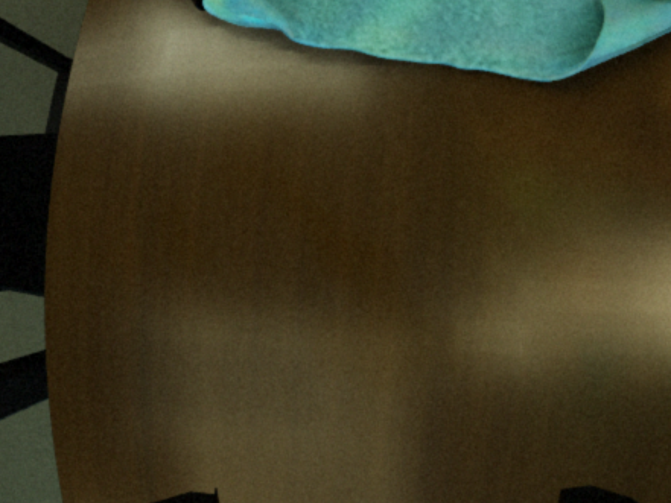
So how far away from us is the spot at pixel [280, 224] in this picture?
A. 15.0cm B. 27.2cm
A. 15.0cm
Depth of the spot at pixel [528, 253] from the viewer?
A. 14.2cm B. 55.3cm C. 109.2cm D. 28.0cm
A. 14.2cm
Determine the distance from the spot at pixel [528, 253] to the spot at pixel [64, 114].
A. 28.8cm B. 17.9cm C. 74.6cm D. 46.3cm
B. 17.9cm
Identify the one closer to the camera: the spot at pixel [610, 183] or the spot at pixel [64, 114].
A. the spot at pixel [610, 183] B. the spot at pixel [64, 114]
A. the spot at pixel [610, 183]
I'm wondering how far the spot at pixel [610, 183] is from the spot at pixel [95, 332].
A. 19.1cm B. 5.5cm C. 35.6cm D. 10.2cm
A. 19.1cm
